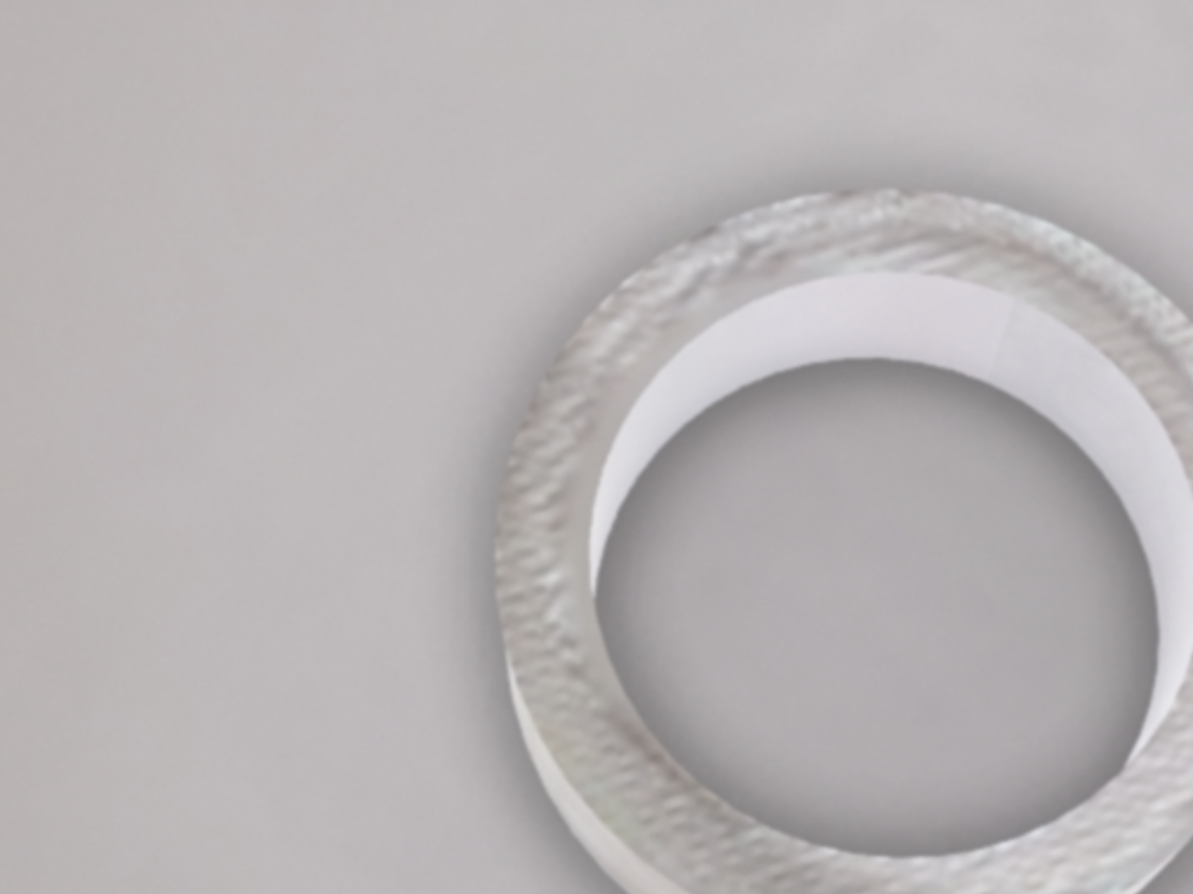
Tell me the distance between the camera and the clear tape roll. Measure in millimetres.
Roughly 165 mm from the viewpoint.
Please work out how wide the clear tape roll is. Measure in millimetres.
Around 51 mm, I'd say.
